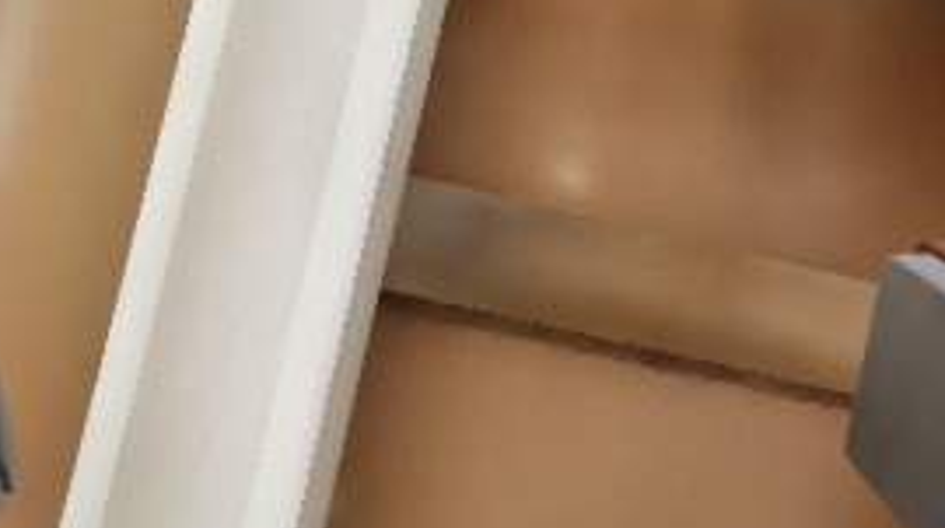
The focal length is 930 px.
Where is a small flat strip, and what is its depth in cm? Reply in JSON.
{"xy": [694, 284], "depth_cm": 14.4}
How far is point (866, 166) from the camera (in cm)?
15.2
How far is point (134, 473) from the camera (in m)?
0.101
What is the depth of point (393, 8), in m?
0.108
